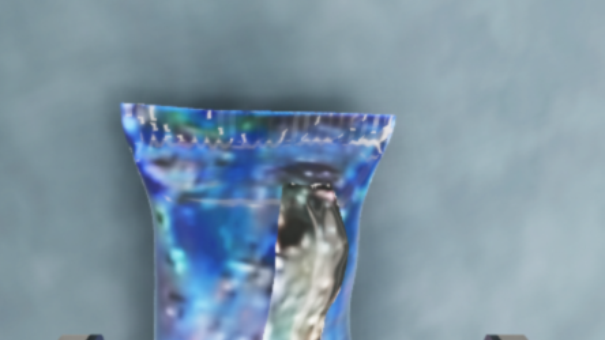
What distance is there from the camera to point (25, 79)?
0.20 m

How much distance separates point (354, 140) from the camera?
186mm

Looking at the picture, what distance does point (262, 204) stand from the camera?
6.86 inches

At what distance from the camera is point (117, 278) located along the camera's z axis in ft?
0.69

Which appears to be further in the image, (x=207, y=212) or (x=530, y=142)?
(x=530, y=142)

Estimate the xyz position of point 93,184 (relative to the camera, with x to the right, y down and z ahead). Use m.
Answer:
(-0.055, 0.004, 0.205)

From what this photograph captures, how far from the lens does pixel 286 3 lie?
0.20 meters

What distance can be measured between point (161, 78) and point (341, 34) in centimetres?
4.7

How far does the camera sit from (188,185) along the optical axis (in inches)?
6.95

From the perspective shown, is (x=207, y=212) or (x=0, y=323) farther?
(x=0, y=323)

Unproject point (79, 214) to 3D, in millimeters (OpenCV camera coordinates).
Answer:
(-59, 12, 207)

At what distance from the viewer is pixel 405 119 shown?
203mm

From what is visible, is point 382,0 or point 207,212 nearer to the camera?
point 207,212

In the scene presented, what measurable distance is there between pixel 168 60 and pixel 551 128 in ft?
0.33

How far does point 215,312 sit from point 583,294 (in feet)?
0.34

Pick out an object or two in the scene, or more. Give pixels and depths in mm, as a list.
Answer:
- blue snack packet [251, 208]: 174 mm

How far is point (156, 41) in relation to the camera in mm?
199
